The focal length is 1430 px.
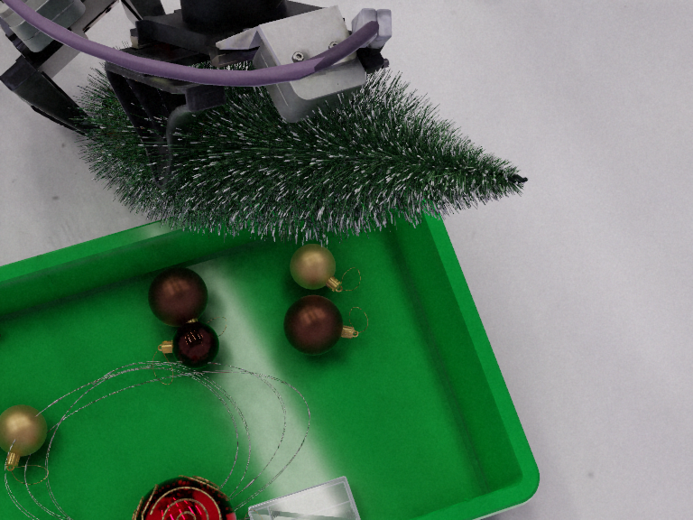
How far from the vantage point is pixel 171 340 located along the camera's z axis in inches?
37.00

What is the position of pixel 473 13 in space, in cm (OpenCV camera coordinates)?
(9.5, -18.5, 107.0)

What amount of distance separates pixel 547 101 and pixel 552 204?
8.2 centimetres

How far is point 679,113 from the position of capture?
1048mm

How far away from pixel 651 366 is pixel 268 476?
273mm

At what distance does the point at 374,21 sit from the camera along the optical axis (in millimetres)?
682

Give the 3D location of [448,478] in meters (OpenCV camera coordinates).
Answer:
(0.067, 0.143, 0.935)

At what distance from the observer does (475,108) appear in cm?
104.2

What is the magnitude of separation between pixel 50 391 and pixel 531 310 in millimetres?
332

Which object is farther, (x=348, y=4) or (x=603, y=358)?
(x=348, y=4)

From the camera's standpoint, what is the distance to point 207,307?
96.9 cm

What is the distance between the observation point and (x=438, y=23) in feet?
3.496

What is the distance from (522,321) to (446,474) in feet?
0.406

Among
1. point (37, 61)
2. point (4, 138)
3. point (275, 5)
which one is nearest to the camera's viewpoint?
point (275, 5)

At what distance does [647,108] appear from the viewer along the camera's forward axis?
1.048m

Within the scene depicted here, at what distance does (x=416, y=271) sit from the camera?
96.7 centimetres

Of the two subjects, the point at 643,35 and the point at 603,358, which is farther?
the point at 643,35
